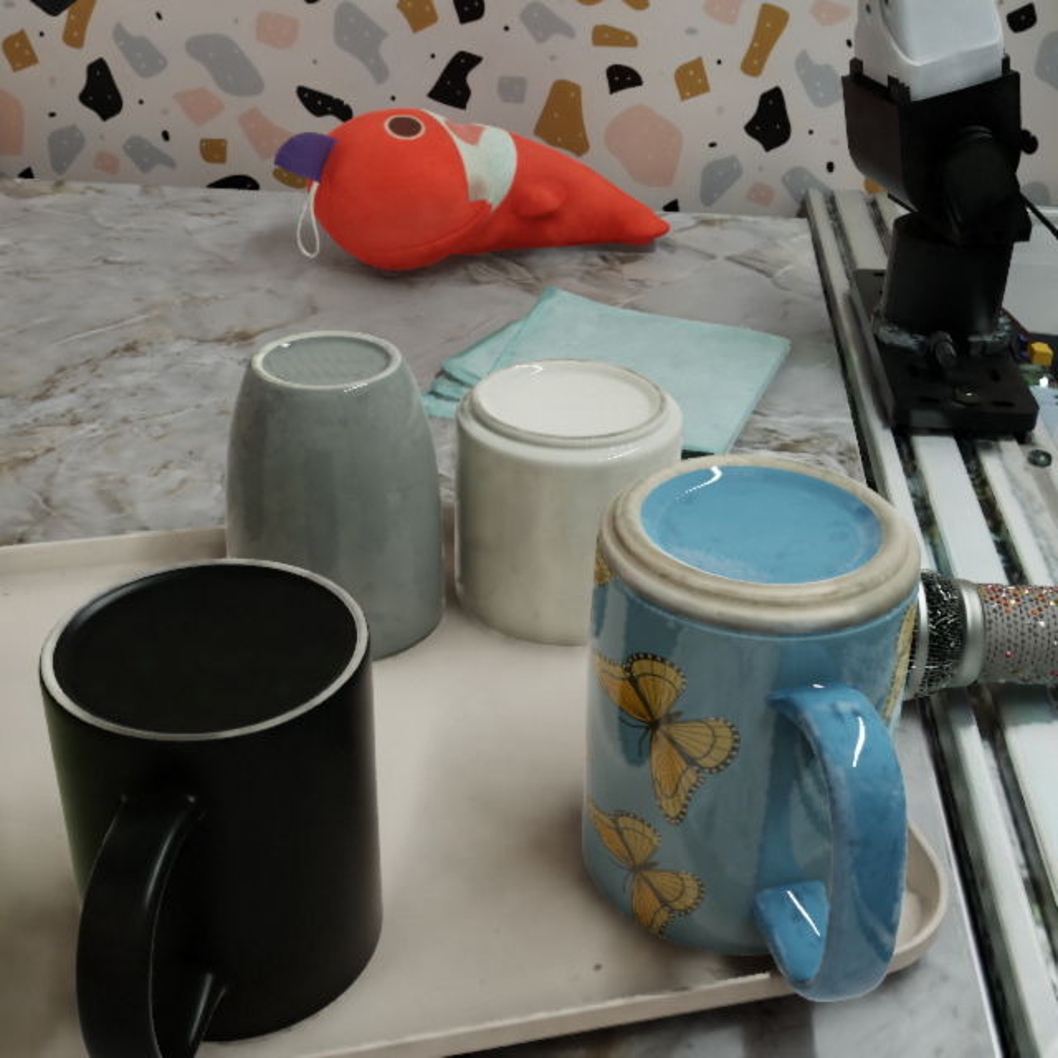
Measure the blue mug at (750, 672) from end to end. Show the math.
True size ≈ 13.8 cm
Opposite edges: (737, 955), (761, 454)
Size in pixels = √((761 − 737)² + (955 − 454)²) = 502 px
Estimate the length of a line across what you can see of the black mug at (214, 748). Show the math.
True size ≈ 12.4 cm
Opposite edges: (193, 560), (248, 1038)
Size in pixels = √((248 − 193)² + (1038 − 560)²) = 481 px
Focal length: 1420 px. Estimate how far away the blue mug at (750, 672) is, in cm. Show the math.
Distance from the camera = focal length × true size ÷ size in pixels = 1420 × 13.8 ÷ 502 = 39.0 cm
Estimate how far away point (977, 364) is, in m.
0.735
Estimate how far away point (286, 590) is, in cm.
37.5
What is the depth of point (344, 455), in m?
0.471
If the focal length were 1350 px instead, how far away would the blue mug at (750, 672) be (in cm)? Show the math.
Distance from the camera = focal length × true size ÷ size in pixels = 1350 × 13.8 ÷ 502 = 37.1 cm
